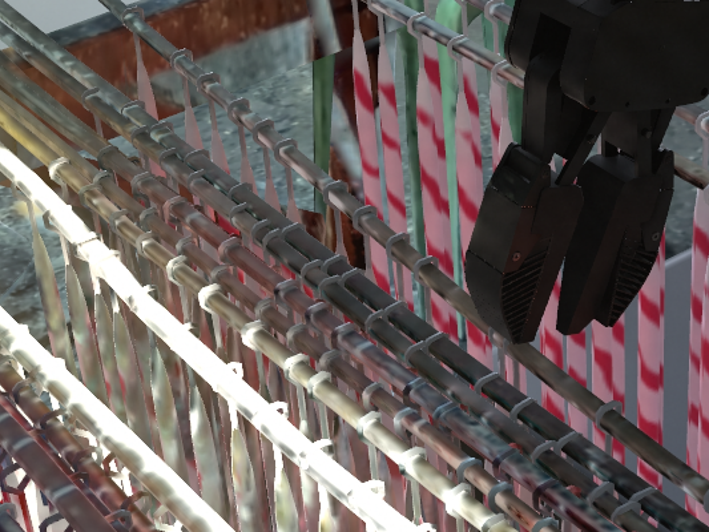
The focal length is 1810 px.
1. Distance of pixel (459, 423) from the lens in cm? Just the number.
80.1
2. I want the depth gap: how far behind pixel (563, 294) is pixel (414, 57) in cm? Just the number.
101.5
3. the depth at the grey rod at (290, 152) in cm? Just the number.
101.1
